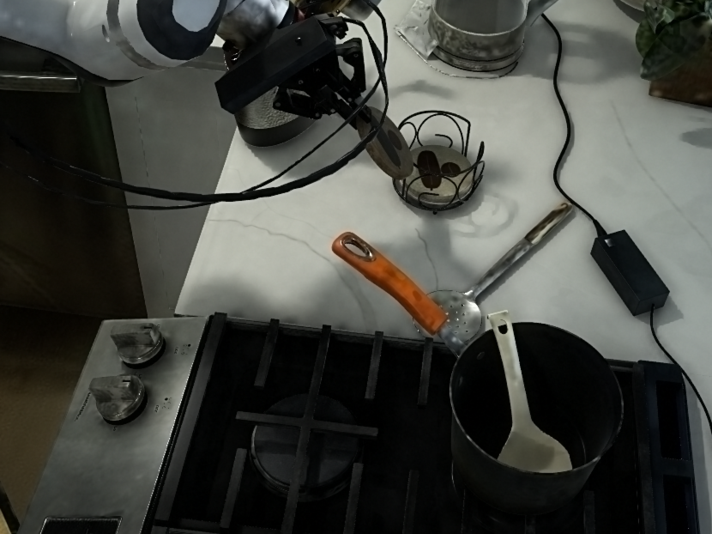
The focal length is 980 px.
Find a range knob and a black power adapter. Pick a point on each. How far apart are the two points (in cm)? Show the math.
Range knob: pixel (114, 391), depth ≈ 104.4 cm
Black power adapter: pixel (639, 294), depth ≈ 120.1 cm
Gap in the image plane ≈ 59.8 cm
Depth gap = 120.1 - 104.4 = 15.7 cm
Distance = √(gap in the image plane² + depth gap²) = √(59.8² + 15.7²) = 61.8 cm
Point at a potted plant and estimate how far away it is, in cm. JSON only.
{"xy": [705, 24], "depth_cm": 135.8}
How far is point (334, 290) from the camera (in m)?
1.201
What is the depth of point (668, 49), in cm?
137.4
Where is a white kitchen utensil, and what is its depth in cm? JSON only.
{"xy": [518, 452], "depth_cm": 101.6}
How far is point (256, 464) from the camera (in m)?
1.040
